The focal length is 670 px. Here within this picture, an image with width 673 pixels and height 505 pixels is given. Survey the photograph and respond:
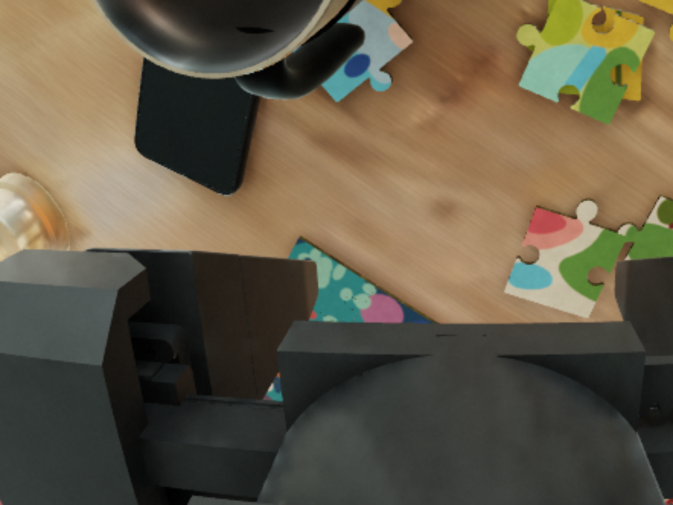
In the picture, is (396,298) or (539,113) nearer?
(539,113)

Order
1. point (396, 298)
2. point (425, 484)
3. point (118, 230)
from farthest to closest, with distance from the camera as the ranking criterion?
1. point (118, 230)
2. point (396, 298)
3. point (425, 484)

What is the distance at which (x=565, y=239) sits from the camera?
35.9 cm

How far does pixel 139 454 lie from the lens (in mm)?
111

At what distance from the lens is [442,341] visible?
88 mm

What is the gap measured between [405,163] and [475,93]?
0.197 ft

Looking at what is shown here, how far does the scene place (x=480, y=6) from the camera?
308mm

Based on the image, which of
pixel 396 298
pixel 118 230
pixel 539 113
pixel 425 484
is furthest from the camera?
pixel 118 230

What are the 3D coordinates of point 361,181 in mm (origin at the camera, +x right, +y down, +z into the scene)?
(15, -41, 392)

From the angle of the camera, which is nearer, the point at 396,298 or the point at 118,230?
the point at 396,298

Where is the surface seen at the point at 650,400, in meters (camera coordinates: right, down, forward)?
(0.050, 0.025, 0.099)

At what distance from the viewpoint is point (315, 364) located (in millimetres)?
88

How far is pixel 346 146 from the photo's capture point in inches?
15.05

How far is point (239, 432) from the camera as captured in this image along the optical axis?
112mm

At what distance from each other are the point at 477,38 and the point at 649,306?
20.6cm

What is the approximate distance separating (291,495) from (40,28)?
1.455ft

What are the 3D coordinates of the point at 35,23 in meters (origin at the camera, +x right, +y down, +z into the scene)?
(-0.215, -0.150, 0.421)

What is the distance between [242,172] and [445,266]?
0.136 m

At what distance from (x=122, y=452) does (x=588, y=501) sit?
0.076m

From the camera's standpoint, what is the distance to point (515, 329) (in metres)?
0.090

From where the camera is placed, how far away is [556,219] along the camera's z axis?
1.163 feet
